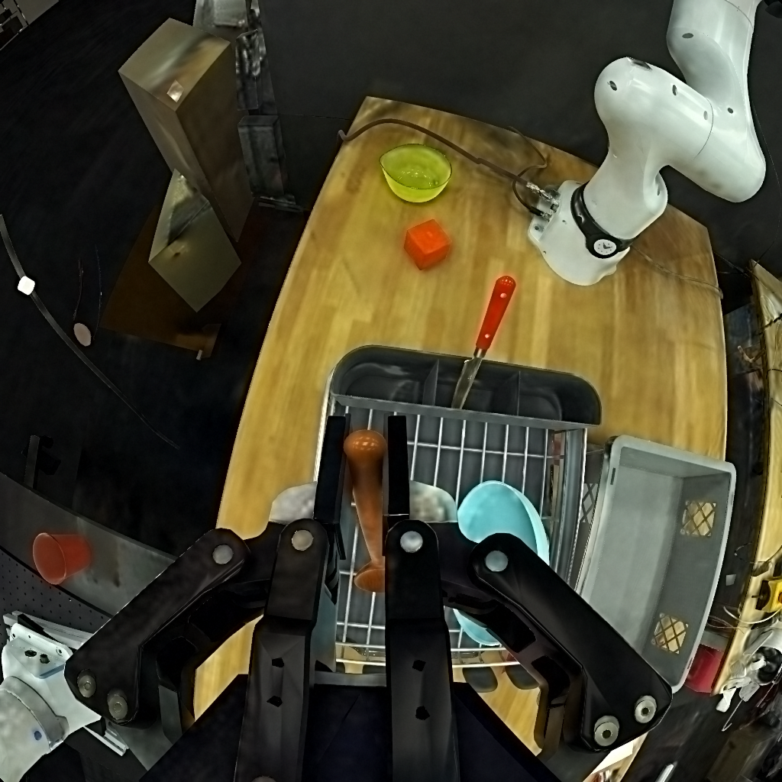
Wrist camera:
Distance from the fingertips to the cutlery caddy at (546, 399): forty-two centimetres.
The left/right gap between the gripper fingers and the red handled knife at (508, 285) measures eleven centimetres right.
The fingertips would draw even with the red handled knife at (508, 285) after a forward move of twenty-one centimetres.
